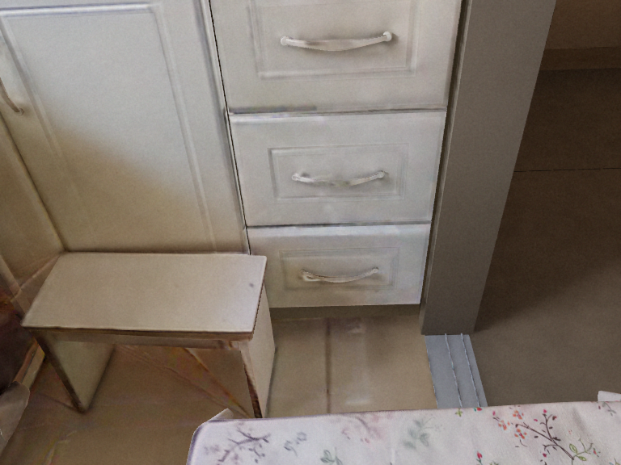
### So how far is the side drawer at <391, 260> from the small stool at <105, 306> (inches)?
19.2

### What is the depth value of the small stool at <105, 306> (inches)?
33.8

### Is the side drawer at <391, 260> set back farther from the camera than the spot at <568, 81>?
Nope

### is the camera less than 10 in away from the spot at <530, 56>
Nope

